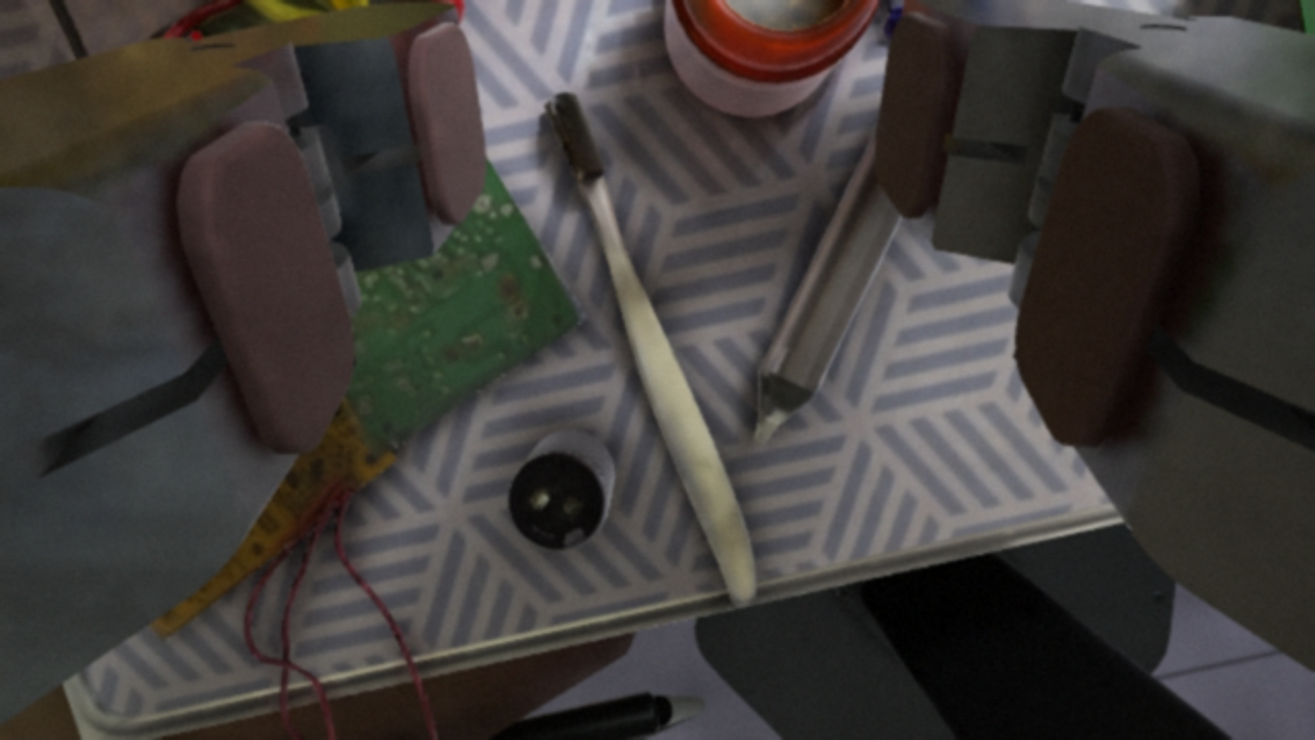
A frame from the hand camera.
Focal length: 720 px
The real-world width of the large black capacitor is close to 3.3 centimetres.
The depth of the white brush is 27.1 centimetres.
